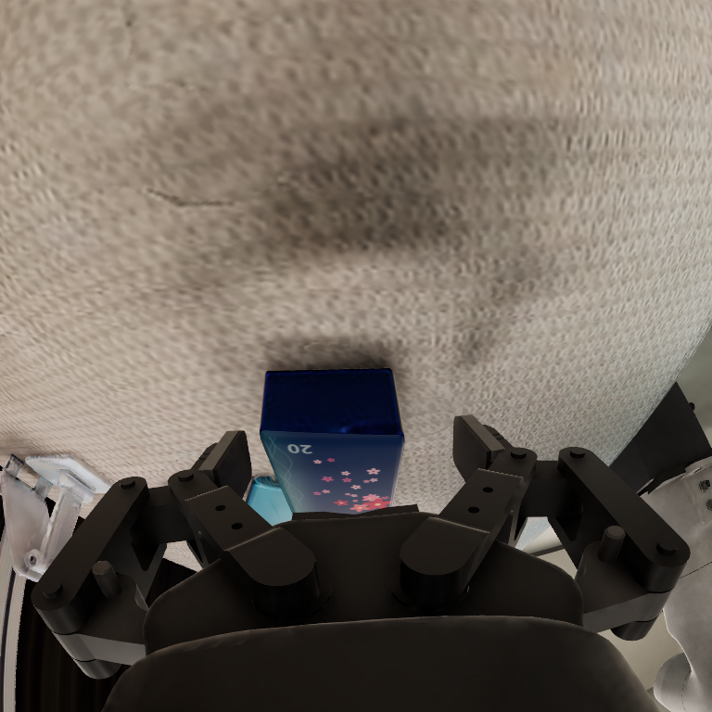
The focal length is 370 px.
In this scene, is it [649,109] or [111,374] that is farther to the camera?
[111,374]

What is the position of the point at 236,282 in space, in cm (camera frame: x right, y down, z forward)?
(-4.0, -2.5, 11.8)

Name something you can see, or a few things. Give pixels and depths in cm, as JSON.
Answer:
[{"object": "dark blue box", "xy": [353, 451], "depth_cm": 13.8}, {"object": "phone stand", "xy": [26, 513], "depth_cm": 20.5}]

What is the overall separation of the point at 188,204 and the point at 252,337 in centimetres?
5.8

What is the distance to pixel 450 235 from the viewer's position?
109mm

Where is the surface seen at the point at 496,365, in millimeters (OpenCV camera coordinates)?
(63, 4, 158)

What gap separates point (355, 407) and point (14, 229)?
0.148m

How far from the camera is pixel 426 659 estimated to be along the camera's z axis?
0.068 ft

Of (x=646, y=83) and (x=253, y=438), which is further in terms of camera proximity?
(x=253, y=438)

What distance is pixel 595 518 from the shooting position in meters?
0.072

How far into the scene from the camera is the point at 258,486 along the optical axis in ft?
0.745

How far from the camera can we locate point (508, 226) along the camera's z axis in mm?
107

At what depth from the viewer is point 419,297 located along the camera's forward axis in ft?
0.418

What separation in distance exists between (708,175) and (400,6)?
0.418ft

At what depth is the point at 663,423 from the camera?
16.14 inches

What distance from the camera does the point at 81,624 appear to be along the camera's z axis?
4.5 centimetres

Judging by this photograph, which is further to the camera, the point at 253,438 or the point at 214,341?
the point at 253,438

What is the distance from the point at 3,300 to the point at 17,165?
70 millimetres
